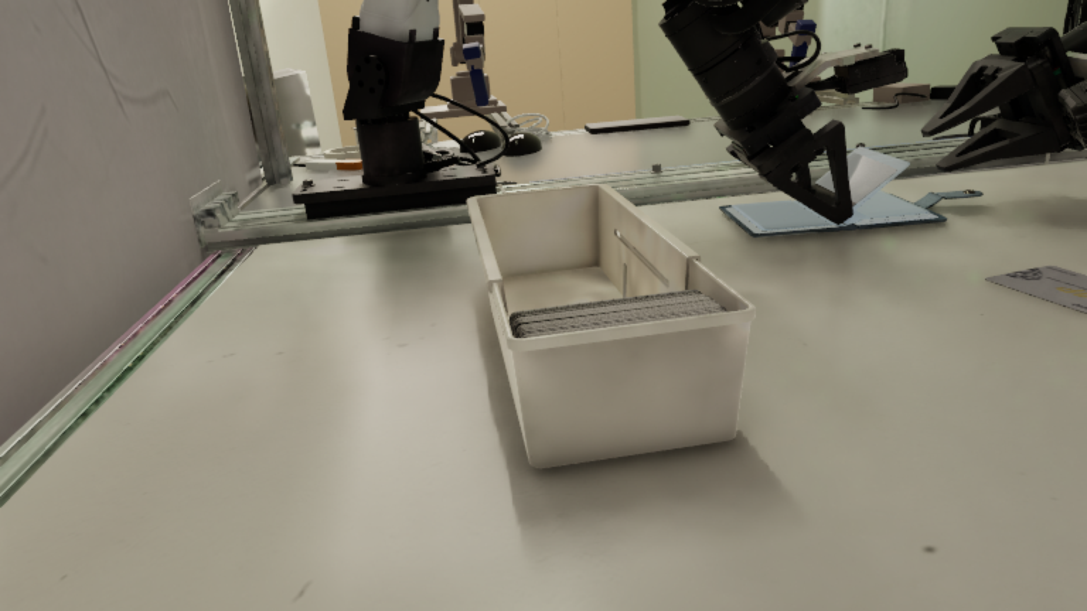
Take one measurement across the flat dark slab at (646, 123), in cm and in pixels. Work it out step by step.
True size ≈ 17.2 cm
Edges: (584, 129), (689, 120)
Apparent size = sqrt((689 - 584)^2 + (129 - 120)^2) = 105 px
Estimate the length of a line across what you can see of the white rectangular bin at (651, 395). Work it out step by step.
True size ≈ 10.0 cm
Edges: (498, 333), (744, 297)
Apparent size = sqrt((744 - 498)^2 + (333 - 297)^2) = 249 px
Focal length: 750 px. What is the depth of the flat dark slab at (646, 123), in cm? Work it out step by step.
Distance from the camera = focal length * true size / apparent size = 750 * 17.2 / 105 = 122.9 cm
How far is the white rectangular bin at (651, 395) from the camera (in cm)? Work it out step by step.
Distance from the camera = focal length * true size / apparent size = 750 * 10.0 / 249 = 30.1 cm
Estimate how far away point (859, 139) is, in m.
0.976
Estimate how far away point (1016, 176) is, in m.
0.732
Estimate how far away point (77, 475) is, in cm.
32.7
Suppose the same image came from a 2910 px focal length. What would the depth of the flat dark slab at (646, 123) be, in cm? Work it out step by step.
Distance from the camera = focal length * true size / apparent size = 2910 * 17.2 / 105 = 476.7 cm
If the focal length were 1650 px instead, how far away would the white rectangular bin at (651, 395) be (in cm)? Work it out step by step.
Distance from the camera = focal length * true size / apparent size = 1650 * 10.0 / 249 = 66.3 cm
